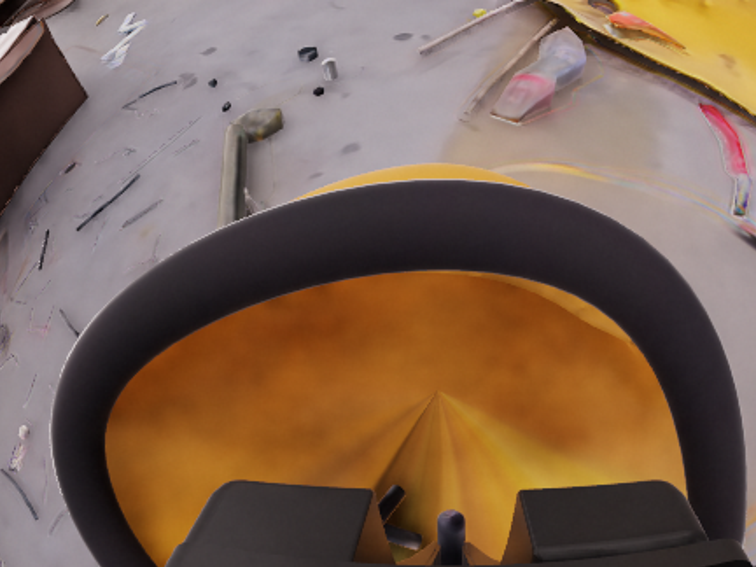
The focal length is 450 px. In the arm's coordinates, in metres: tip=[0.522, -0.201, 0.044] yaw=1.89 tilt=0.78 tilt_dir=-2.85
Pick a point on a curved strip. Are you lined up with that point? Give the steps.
Curved strip: pixel (730, 149)
Going straight down, the gripper lands at: (448, 539)
Offset right in the picture ≈ 0.247 m
Offset up in the picture ≈ 0.278 m
Picture right, in the arm's axes = (cos(yaw), sin(yaw)) = (cos(1.89), sin(1.89)) = (-0.314, 0.949)
Picture up, in the arm's axes = (-sin(yaw), cos(yaw)) = (-0.949, -0.314)
Move = offset right × picture right + offset up × picture up = 0.247 × (-0.314, 0.949) + 0.278 × (-0.949, -0.314) = (-0.341, 0.147) m
New position = tip + move = (0.522, -0.201) + (-0.341, 0.147) = (0.181, -0.054) m
Length of the move = √((-0.341)² + 0.147²) = 0.371 m
Lined up (within 0.02 m)? 0.371 ≥ 0.02, so no
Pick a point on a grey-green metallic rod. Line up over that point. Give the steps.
Grey-green metallic rod: pixel (231, 196)
Going straight down, the gripper lands at: (448, 539)
Offset right in the picture ≈ -0.143 m
Offset up in the picture ≈ 0.202 m
Picture right, in the arm's axes = (cos(yaw), sin(yaw)) = (cos(1.89), sin(1.89)) = (-0.314, 0.949)
Picture up, in the arm's axes = (-sin(yaw), cos(yaw)) = (-0.949, -0.314)
Move = offset right × picture right + offset up × picture up = -0.143 × (-0.314, 0.949) + 0.202 × (-0.949, -0.314) = (-0.147, -0.199) m
New position = tip + move = (0.522, -0.201) + (-0.147, -0.199) = (0.375, -0.400) m
Length of the move = √((-0.147)² + (-0.199)²) = 0.247 m
Lined up before the move (within 0.02 m)? 0.247 ≥ 0.02, so no
